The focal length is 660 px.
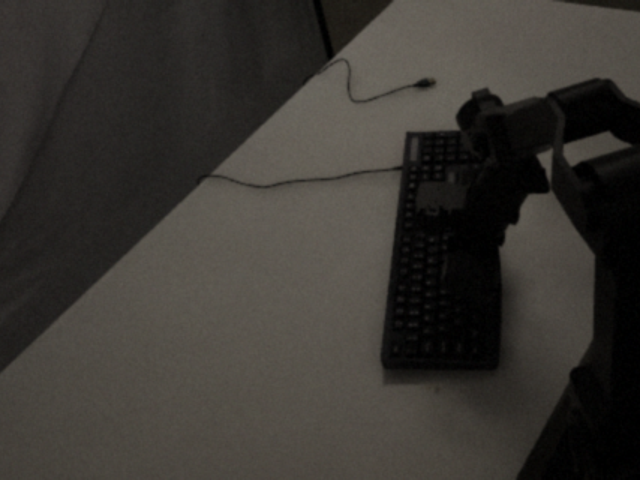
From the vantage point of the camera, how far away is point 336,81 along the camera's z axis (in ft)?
4.20

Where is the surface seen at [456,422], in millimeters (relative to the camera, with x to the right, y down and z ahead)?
(158, 210, 757)

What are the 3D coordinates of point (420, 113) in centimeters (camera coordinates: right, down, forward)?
(17.7, -22.3, 115.5)

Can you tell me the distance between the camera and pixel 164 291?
1.01 metres

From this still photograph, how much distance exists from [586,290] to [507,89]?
450 mm

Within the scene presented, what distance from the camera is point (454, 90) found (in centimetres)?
117.5

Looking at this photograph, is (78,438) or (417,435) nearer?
(417,435)

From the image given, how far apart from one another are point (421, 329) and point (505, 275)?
146 mm

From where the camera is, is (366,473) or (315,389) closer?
(366,473)

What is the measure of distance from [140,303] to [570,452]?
0.64 m

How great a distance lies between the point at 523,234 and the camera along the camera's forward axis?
918 millimetres

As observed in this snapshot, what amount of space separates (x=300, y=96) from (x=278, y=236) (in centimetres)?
36.6

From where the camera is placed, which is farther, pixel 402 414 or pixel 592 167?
pixel 402 414

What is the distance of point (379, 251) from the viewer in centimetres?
96.1

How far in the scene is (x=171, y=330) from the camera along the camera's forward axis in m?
0.95

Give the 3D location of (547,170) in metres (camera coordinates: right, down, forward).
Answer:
(0.345, -0.106, 0.991)

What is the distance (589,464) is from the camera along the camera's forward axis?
581 millimetres

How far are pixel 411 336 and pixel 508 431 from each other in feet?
0.52

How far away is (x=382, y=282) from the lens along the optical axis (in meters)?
0.92

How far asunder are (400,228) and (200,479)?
430 millimetres

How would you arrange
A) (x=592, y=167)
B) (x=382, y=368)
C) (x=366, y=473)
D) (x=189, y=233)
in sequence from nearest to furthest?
(x=592, y=167), (x=366, y=473), (x=382, y=368), (x=189, y=233)

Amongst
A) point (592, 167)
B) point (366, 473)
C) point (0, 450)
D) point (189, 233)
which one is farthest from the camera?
point (189, 233)

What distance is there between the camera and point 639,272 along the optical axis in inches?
17.61
